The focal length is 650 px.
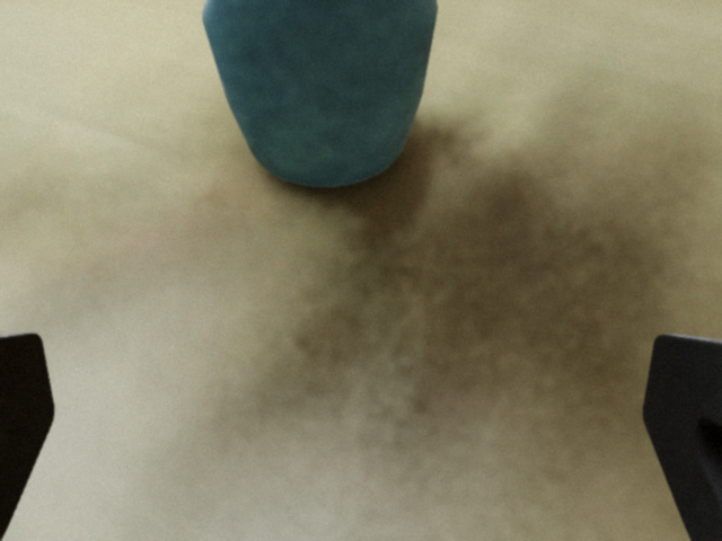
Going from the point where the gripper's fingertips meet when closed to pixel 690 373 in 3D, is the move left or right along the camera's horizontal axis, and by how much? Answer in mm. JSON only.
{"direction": "right", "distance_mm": 45}

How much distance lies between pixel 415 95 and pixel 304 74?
4.7 centimetres

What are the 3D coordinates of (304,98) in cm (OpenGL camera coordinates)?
(-1.8, 5.4, -20.6)

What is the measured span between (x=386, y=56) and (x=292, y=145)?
0.148 feet

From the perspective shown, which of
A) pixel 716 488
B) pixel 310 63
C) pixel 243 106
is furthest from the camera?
pixel 243 106

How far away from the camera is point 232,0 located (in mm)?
201

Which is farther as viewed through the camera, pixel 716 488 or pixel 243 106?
pixel 243 106

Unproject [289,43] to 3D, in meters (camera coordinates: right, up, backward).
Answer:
(-0.021, 0.068, -0.195)

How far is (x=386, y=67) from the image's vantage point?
0.668ft

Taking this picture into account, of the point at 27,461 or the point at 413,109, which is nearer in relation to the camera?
the point at 27,461

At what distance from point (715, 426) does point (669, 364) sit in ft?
0.03

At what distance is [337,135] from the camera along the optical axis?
8.60 inches

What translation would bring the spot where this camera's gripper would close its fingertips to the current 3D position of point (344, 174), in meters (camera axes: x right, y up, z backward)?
(-0.004, 0.050, -0.139)

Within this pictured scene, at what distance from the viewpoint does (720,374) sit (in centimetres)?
7.8

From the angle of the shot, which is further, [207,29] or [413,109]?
[413,109]

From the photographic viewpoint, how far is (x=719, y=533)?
0.08 meters

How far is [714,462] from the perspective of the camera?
8.2 cm

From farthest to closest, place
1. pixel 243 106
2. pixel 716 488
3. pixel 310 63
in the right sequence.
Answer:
1. pixel 243 106
2. pixel 310 63
3. pixel 716 488

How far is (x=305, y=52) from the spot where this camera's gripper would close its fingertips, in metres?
0.13

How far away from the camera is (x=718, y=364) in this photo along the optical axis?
0.08 metres

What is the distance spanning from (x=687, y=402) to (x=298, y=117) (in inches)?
6.18

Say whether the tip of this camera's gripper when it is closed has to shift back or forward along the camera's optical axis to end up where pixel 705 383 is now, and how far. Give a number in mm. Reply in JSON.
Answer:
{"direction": "back", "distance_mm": 17}

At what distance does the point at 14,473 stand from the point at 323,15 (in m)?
0.15

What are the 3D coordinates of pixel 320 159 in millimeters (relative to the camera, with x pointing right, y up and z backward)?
(-14, 39, -228)

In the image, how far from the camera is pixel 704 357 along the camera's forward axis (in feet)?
0.27

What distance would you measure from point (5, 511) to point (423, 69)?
0.18 metres

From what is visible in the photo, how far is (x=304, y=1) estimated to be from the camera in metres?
0.19
